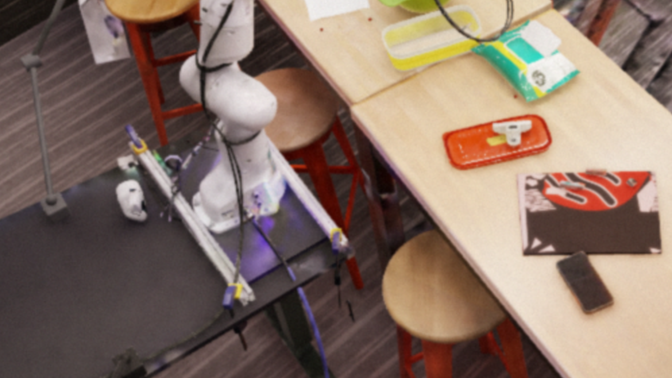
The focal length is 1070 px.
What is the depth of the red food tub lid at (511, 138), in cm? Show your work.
Real size ≈ 24.3 cm
Endpoints: (445, 153), (548, 130)
Apparent size = √((548 − 445)² + (153 − 130)²) = 106 px
Distance from the camera = focal length × real size ÷ apparent size = 1070 × 24.3 ÷ 106 = 245.3 cm
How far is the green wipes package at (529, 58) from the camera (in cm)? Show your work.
Real size ≈ 16.0 cm
Endpoints: (502, 75), (559, 40)
Apparent size = √((559 − 502)² + (75 − 40)²) = 67 px
Distance from the camera = focal length × real size ÷ apparent size = 1070 × 16.0 ÷ 67 = 255.5 cm
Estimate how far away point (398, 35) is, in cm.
264.3
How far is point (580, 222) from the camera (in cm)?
225.1
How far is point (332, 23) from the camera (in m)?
2.74
